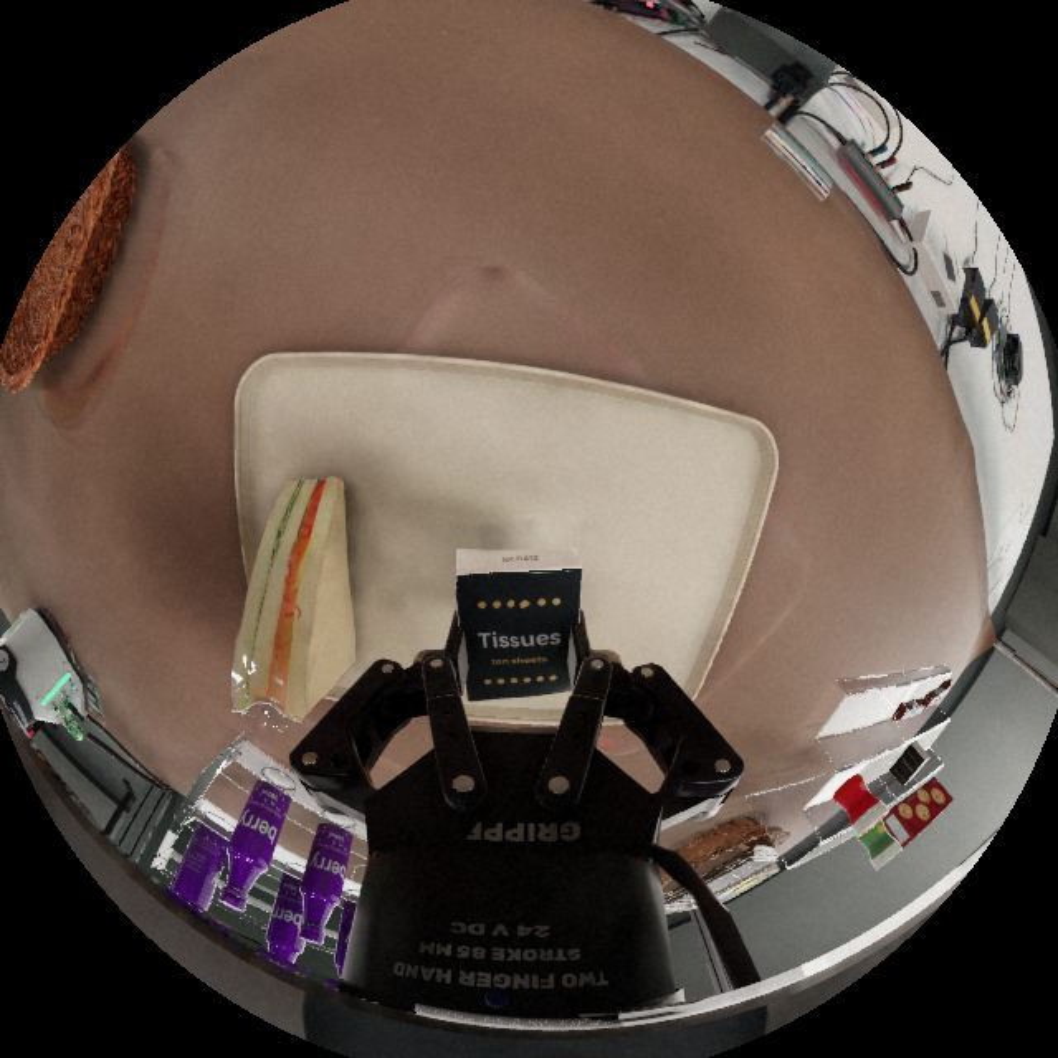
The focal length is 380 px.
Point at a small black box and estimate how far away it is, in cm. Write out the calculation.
Location: (508, 645)
Opposite edges: (459, 625), (579, 622)
Span in the image = √((579 - 459)² + (625 - 622)²) = 120 px
True span ≈ 5.3 cm
Depth = focal length × true span / span in the image = 380 × 5.3 / 120 = 16.8 cm
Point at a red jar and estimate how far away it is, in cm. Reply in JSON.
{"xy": [848, 799], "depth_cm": 29.3}
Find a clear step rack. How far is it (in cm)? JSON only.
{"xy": [822, 827], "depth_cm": 28.7}
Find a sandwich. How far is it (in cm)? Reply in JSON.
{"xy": [311, 615], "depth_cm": 18.1}
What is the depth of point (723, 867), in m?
0.40
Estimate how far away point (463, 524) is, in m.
0.24
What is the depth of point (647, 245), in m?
0.20
